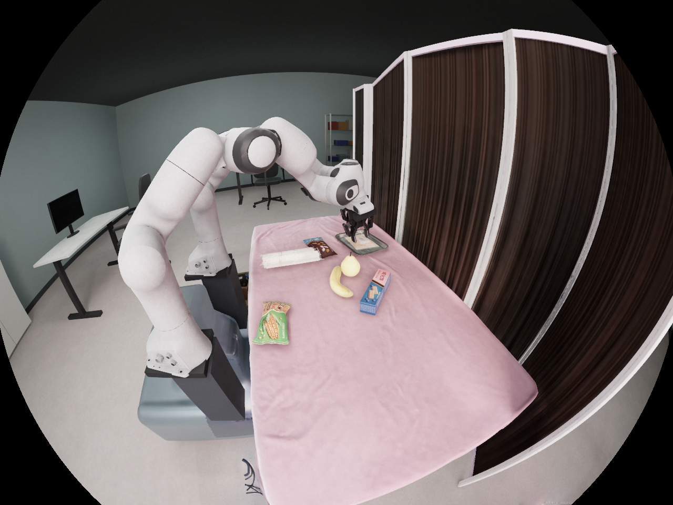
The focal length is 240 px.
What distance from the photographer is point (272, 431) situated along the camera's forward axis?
1.310ft

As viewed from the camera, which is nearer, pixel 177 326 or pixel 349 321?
pixel 177 326

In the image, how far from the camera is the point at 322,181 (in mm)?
803

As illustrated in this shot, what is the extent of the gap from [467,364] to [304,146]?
73.0 centimetres

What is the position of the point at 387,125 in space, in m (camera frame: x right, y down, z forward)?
(0.300, -0.743, 1.233)

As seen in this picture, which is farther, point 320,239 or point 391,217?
point 391,217

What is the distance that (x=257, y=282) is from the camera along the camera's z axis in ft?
2.917

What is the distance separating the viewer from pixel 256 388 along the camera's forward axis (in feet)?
1.620

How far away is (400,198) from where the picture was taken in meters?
1.108

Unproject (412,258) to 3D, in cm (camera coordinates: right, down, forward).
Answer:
(34.9, 2.5, 105.5)

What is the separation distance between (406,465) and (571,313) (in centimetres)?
62.5

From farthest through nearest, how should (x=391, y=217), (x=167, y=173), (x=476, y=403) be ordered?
(x=391, y=217) → (x=476, y=403) → (x=167, y=173)

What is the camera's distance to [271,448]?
36.1 centimetres

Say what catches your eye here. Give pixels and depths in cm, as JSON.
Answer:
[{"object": "yellow banana", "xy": [337, 274], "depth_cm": 88.5}, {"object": "metal tray", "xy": [350, 246], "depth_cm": 115.5}, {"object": "corn chips bag", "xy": [275, 317], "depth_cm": 67.4}]

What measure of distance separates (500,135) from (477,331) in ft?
2.087

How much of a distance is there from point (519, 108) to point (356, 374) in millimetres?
882

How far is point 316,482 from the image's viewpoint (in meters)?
0.302

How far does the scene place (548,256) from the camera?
0.537 metres
